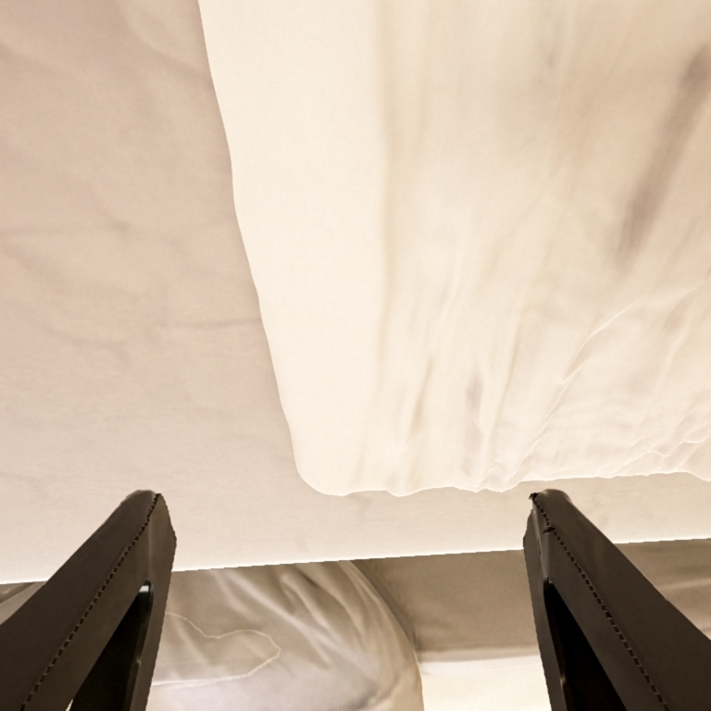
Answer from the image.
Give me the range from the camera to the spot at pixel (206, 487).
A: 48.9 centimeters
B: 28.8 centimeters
A: 48.9 centimeters
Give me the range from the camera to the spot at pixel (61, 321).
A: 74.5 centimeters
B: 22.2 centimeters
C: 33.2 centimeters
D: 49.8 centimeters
C: 33.2 centimeters
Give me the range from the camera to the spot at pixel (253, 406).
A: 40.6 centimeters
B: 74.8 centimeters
A: 40.6 centimeters
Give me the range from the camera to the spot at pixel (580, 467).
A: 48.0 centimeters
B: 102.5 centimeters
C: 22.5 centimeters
A: 48.0 centimeters
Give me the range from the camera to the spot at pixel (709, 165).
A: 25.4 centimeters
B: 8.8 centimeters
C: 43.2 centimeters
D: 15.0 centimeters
A: 25.4 centimeters
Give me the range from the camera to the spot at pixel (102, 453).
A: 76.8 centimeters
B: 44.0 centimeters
B: 44.0 centimeters
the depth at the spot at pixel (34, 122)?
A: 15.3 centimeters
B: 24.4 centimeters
B: 24.4 centimeters
